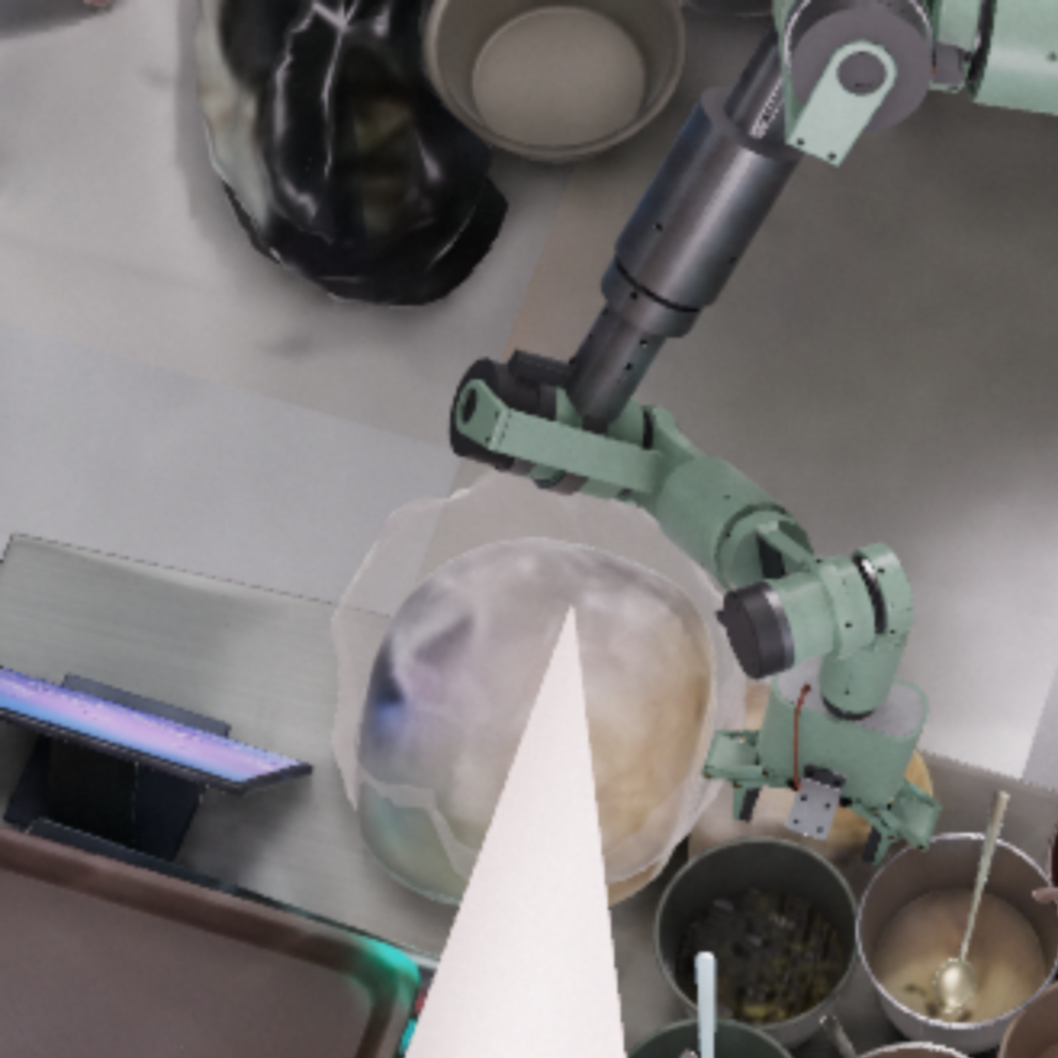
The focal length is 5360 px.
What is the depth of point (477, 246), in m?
4.644
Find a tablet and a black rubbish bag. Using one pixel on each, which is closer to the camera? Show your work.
Tablet: pixel (88, 734), depth ≈ 345.2 cm
Black rubbish bag: pixel (342, 217), depth ≈ 458.0 cm
Compare the depths: 345.2 < 458.0
Closer: tablet
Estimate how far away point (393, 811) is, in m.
3.502
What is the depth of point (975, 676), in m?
4.511
